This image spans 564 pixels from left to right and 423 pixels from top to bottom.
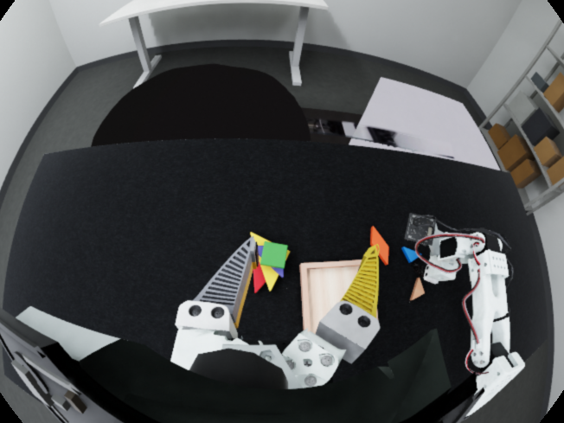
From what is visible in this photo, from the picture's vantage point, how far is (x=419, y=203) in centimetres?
43.9

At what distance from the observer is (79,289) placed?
0.960 feet

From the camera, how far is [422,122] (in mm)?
722

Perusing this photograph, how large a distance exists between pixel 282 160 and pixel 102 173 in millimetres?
394

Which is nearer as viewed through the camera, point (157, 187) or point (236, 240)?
point (236, 240)

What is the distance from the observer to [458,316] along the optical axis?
1.119 ft

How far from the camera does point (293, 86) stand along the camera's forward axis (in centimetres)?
170.0

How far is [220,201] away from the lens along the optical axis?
1.297ft

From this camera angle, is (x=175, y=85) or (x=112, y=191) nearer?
(x=112, y=191)

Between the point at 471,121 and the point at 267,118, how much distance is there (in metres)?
0.988

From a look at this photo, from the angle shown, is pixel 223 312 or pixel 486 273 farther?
pixel 486 273

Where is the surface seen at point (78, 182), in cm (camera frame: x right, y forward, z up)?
(-45.9, 37.8, 6.3)

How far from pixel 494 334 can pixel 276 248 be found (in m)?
0.324

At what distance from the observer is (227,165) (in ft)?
1.404

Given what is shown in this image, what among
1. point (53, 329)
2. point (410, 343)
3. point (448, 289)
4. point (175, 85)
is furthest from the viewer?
point (175, 85)

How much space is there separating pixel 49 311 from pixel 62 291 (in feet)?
0.204

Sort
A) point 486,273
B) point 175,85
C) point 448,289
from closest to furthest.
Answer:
1. point 486,273
2. point 448,289
3. point 175,85

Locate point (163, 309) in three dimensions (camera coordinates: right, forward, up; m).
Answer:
(-0.184, 0.309, -0.154)

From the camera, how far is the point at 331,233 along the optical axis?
0.392 metres

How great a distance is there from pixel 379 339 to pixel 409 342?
0.065m

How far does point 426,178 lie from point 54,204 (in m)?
0.872

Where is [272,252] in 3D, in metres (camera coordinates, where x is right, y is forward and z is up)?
(-0.014, 0.334, -0.059)

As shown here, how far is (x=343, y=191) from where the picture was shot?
0.430 m
